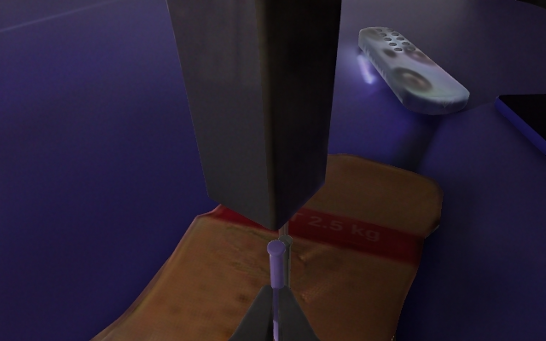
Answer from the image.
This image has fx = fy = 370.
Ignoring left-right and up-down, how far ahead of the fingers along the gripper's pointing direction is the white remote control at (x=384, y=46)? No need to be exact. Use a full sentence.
The approach-axis offset between the TCP and the white remote control at (x=384, y=46) is 32 centimetres.
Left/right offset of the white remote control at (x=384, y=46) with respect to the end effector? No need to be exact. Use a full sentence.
In the left-right direction, the white remote control at (x=384, y=46) is displaced from the claw by 11 centimetres right.
